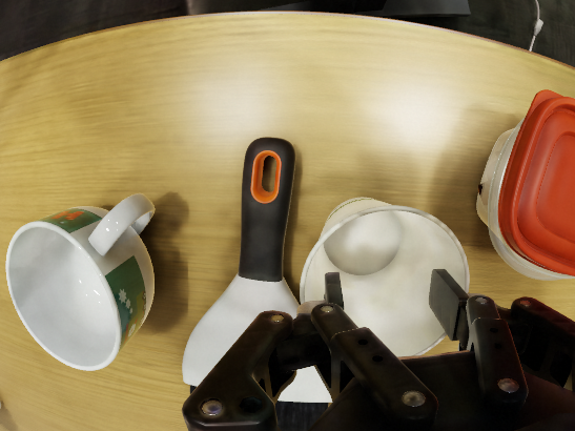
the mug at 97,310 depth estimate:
27.5 cm
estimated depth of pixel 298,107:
23.9 cm
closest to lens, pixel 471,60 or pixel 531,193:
pixel 531,193
